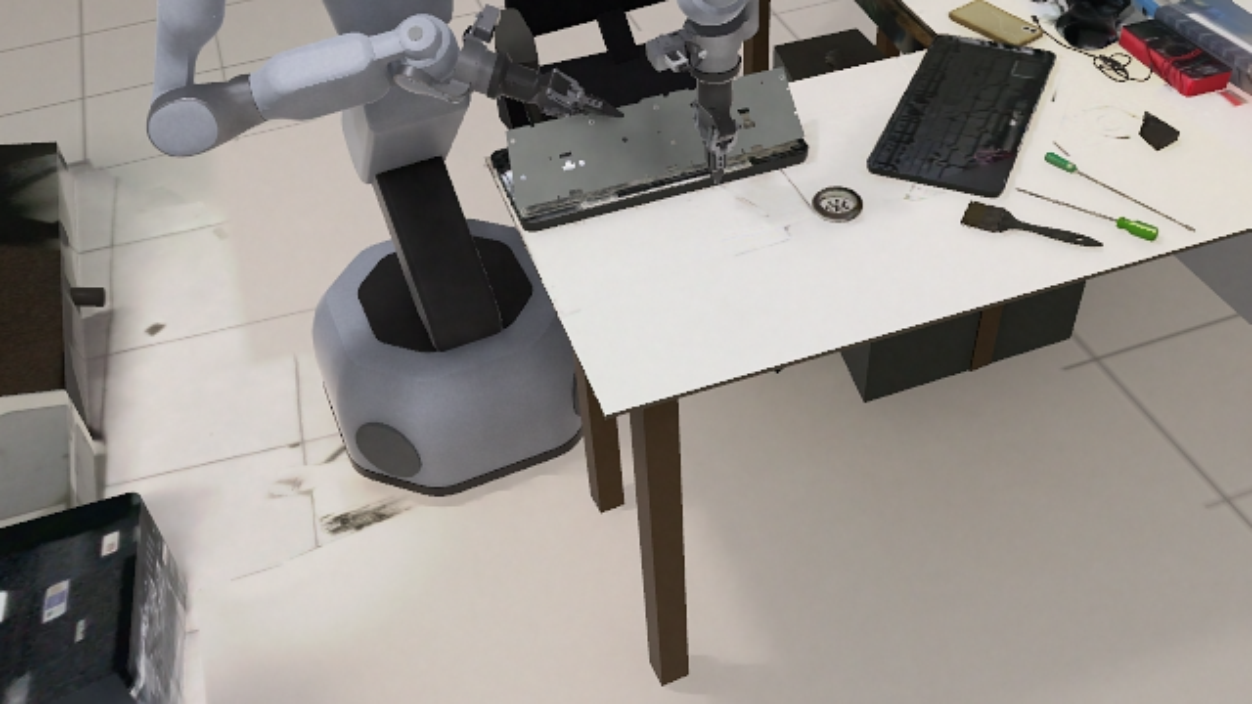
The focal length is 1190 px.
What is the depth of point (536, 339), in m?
2.19
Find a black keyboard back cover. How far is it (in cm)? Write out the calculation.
Location: (963, 137)
Opposite edges: (905, 90), (1024, 137)
Size in the image = √((1024 - 905)² + (137 - 90)²) = 128 px
Physical size ≈ 21.0 cm
Depth = focal length · physical size / size in the image = 1190 · 21.0 / 128 = 195.2 cm
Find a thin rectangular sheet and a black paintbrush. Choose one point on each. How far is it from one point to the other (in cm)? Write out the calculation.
Thin rectangular sheet: pixel (615, 159), depth ≈ 173.6 cm
Black paintbrush: pixel (1000, 223), depth ≈ 165.3 cm
Difference in the image plane ≈ 54.4 cm
Depth difference = 173.6 - 165.3 = 8.3 cm
Total distance = √(difference in the image plane² + depth difference²) = √(54.4² + 8.3²) = 55.0 cm
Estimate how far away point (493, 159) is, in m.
1.83
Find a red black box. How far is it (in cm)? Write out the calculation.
Location: (1162, 42)
Opposite edges: (1123, 25), (1219, 89)
Size in the image = √((1219 - 1123)² + (89 - 25)²) = 115 px
Physical size ≈ 19.4 cm
Depth = focal length · physical size / size in the image = 1190 · 19.4 / 115 = 200.7 cm
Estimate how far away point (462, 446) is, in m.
2.20
